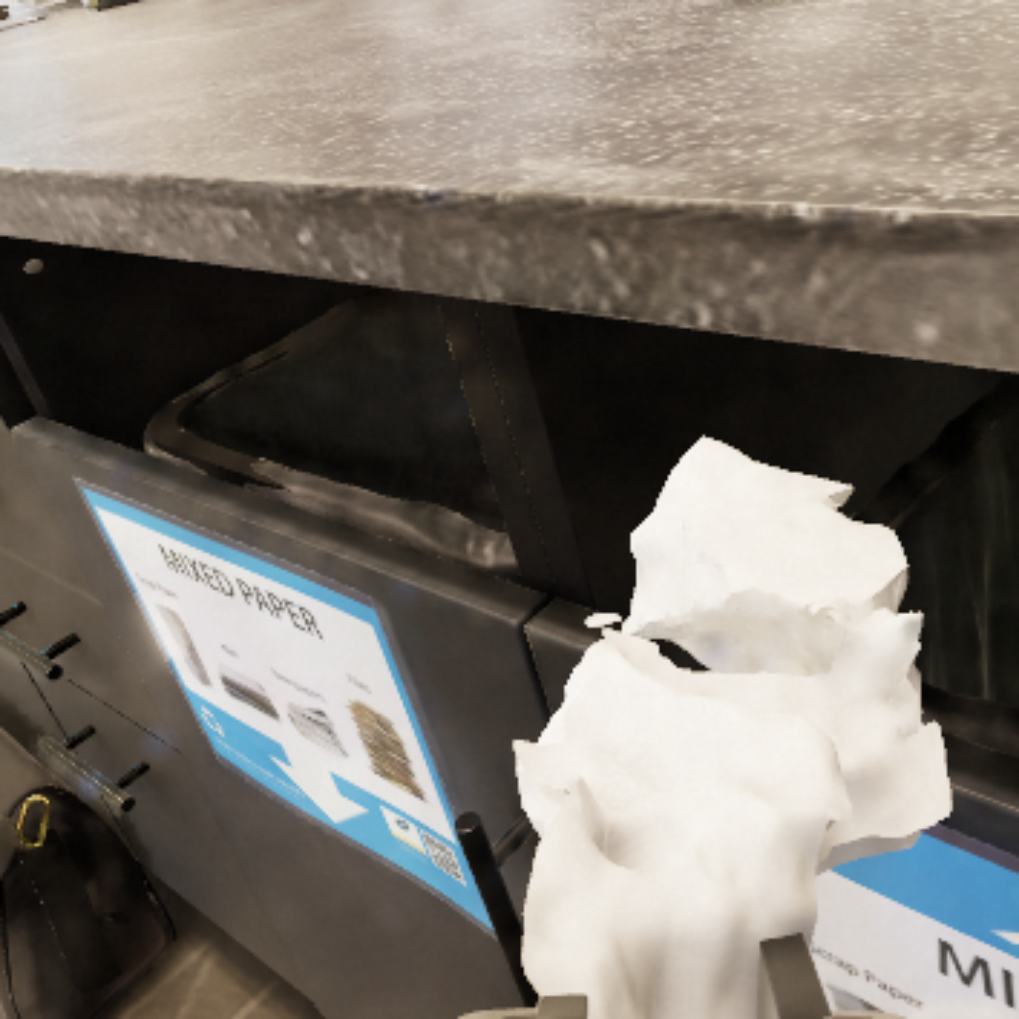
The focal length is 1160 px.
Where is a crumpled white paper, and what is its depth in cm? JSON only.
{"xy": [732, 772], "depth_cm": 18.7}
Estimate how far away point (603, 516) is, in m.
0.439
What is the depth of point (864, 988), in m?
0.411
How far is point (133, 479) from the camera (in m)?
0.629
